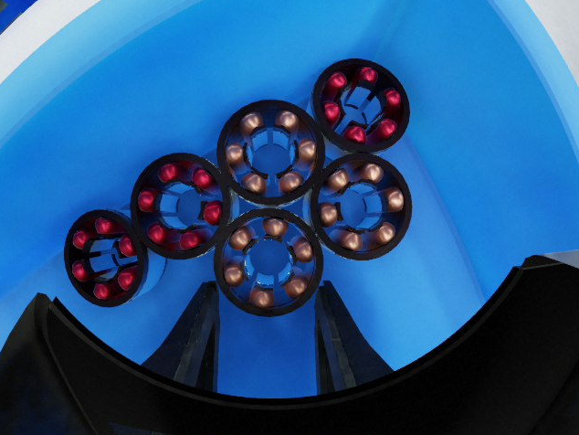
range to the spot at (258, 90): 9.2 cm
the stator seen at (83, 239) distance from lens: 9.2 cm
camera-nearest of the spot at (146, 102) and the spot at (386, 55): The spot at (146, 102)
